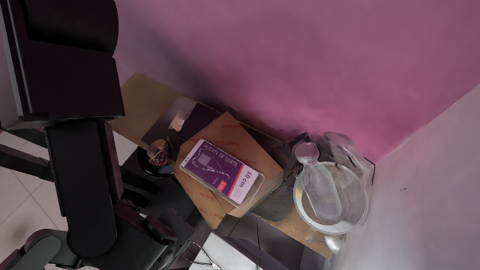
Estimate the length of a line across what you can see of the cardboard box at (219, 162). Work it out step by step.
Physical size: about 24.5 cm
Edges: (197, 132), (252, 206)
Apparent size = sqrt((252 - 197)^2 + (206 - 132)^2) = 92 px
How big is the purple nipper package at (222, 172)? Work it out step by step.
Physical size: about 20.0 cm
Edges: (190, 151), (255, 194)
Apparent size = sqrt((255 - 190)^2 + (194 - 151)^2) = 78 px
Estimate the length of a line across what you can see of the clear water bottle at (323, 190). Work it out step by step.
Physical size: about 6.5 cm
Edges: (307, 196), (335, 187)
Apparent size = sqrt((335 - 307)^2 + (196 - 187)^2) = 29 px
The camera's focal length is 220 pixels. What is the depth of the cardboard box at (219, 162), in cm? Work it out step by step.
Distance from the camera = focal length * physical size / apparent size = 220 * 24.5 / 92 = 58.6 cm
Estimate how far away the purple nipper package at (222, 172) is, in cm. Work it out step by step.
Distance from the camera = focal length * physical size / apparent size = 220 * 20.0 / 78 = 56.4 cm
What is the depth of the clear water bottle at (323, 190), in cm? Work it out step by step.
Distance from the camera = focal length * physical size / apparent size = 220 * 6.5 / 29 = 49.3 cm
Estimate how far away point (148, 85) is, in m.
0.890
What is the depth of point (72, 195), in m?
0.240
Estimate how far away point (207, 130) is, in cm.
60.4
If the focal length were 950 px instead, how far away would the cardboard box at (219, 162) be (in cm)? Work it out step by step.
Distance from the camera = focal length * physical size / apparent size = 950 * 24.5 / 92 = 253.0 cm
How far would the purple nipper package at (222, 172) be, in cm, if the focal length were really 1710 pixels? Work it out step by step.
Distance from the camera = focal length * physical size / apparent size = 1710 * 20.0 / 78 = 438.5 cm
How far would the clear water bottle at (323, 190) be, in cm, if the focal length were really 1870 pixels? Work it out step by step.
Distance from the camera = focal length * physical size / apparent size = 1870 * 6.5 / 29 = 419.1 cm
